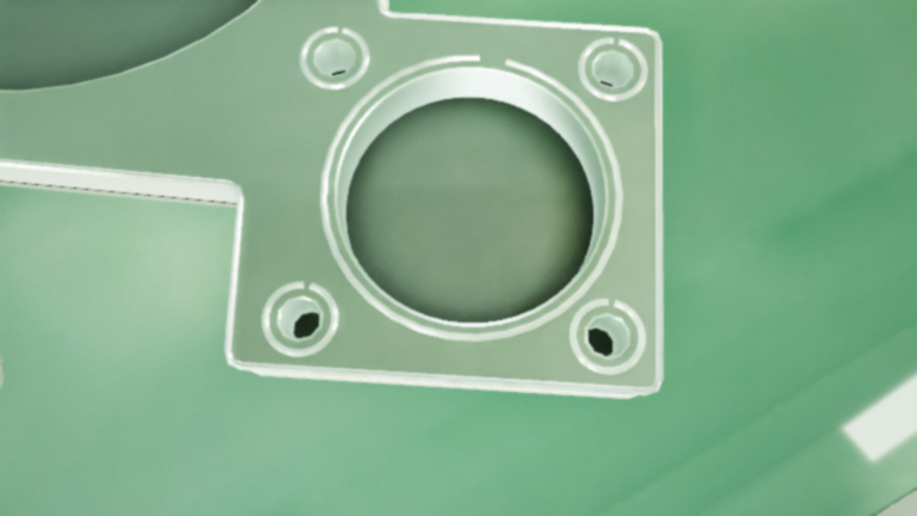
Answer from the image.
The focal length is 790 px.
Query: Robot, how far are your fingertips from pixel [604, 67]? Use a full sentence.
Result: The distance from the fingertips to pixel [604, 67] is 4.1 cm.
Query: Give the lateral move that would center the gripper on pixel [43, 166]. Use a full sentence.
Result: To line the gripper up with pixel [43, 166], it needs to move 4.7 cm to the left.
Query: by how far is pixel [622, 259] above or below the gripper axis in the wrist cam image
Use a full sentence.
Result: Relative to where the jaws point in the wrist view, pixel [622, 259] is 0.1 cm up.
Query: In the gripper frame, where vertically is pixel [43, 166] compared with the gripper's line of pointing? Use a full sentence.
Result: According to the wrist camera, pixel [43, 166] sits relative to the claw's center line at 1.0 cm up.
Query: Determine if the end effector, advanced 0.87 cm along its pointing direction, would still be short of pixel [43, 166]. Yes or no?
Result: yes
Query: Lateral offset direction of pixel [622, 259] relative to the TCP: left or right? Use a full sentence.
Result: The lateral correction needed for pixel [622, 259] is to the right.
Query: How far ahead of the fingertips is pixel [622, 259], measured along the gripper's pointing direction? Use a full sentence.
Result: In the pointing direction, the distance still to close between the jaws and pixel [622, 259] is 1.6 cm.
